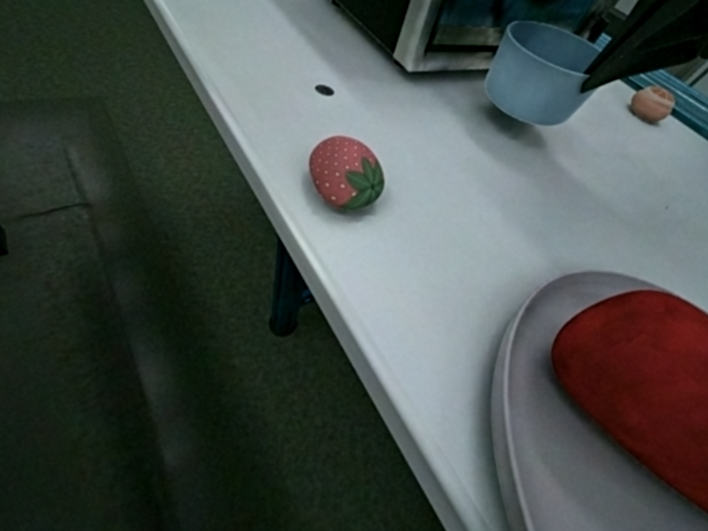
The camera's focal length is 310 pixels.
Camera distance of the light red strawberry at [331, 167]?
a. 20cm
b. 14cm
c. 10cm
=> a
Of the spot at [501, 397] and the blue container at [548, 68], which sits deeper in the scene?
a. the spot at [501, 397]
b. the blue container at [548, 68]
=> b
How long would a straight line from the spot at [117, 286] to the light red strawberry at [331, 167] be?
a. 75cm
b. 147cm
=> a
